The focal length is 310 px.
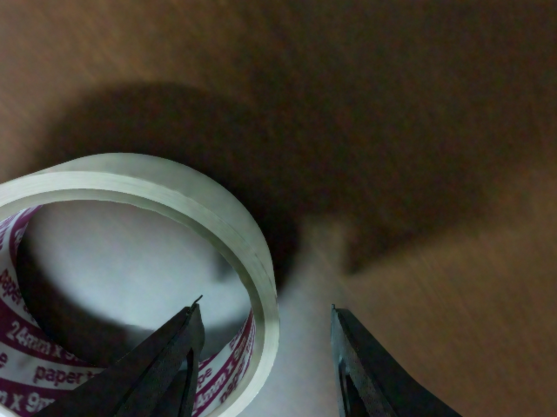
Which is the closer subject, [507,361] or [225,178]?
[225,178]

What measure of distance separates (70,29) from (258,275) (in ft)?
0.262

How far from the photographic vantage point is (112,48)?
0.272 feet

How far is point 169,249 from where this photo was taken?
10.3 centimetres

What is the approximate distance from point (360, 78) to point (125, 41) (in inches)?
2.55

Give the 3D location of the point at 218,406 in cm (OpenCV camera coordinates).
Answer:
(-1.8, 5.9, 9.4)

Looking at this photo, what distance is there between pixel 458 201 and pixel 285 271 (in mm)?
63

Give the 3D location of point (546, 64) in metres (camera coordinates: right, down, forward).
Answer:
(0.080, -0.043, 0.094)

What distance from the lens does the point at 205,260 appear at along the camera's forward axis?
0.345 feet

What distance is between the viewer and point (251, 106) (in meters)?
0.091

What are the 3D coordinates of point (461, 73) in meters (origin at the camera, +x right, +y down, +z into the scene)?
(0.054, -0.040, 0.093)

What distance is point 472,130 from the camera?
0.323 ft

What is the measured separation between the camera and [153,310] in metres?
0.110

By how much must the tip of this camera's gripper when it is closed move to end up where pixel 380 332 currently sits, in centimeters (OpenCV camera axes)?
(4.3, 1.2, 2.5)

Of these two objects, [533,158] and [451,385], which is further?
[451,385]

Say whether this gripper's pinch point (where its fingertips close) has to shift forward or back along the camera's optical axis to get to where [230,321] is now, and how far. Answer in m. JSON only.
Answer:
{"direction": "forward", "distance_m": 0.018}

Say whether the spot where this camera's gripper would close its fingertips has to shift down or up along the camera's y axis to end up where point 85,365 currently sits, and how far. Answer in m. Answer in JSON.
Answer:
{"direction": "down", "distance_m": 0.020}

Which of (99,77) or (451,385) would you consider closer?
(99,77)

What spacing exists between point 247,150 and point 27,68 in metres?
0.061

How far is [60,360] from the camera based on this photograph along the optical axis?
10.7cm

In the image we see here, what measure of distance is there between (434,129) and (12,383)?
14.7 cm

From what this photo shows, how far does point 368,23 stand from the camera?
0.086 metres

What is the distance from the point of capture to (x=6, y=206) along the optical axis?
0.069 metres

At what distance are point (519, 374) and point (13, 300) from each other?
0.642ft

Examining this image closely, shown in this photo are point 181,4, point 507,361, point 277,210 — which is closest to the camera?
point 181,4

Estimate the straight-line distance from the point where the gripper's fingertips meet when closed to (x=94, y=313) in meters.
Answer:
0.061

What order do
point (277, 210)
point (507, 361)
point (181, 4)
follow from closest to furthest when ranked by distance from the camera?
1. point (181, 4)
2. point (277, 210)
3. point (507, 361)
